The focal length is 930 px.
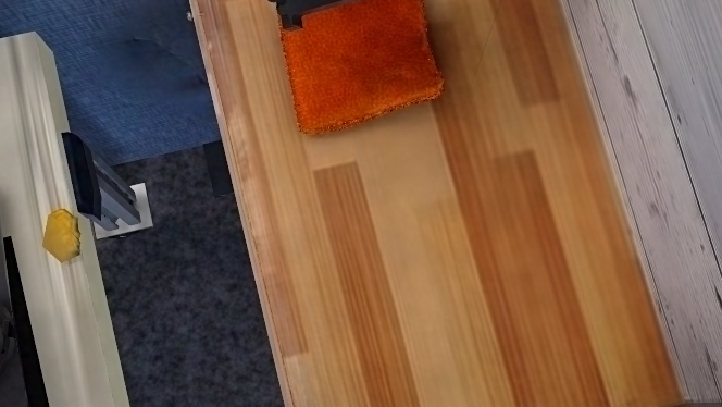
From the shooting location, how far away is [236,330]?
1.13m

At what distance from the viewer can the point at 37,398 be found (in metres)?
0.60

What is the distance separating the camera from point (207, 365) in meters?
1.12

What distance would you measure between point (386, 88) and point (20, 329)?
0.28 metres

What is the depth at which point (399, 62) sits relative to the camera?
24.65 inches

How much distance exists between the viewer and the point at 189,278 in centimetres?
114.7

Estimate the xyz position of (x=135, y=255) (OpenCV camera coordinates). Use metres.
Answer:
(-0.275, 0.063, 1.153)

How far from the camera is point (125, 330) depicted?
113.4 centimetres

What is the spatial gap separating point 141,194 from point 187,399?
0.25m

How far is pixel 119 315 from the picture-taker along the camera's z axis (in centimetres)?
113.7

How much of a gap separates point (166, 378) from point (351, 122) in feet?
1.97

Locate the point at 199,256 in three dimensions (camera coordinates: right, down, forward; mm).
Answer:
(-198, 65, 1153)

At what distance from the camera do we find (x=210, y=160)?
1.17 m

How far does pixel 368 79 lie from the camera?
2.062 feet

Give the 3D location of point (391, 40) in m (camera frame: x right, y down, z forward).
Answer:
(0.021, -0.112, 0.639)
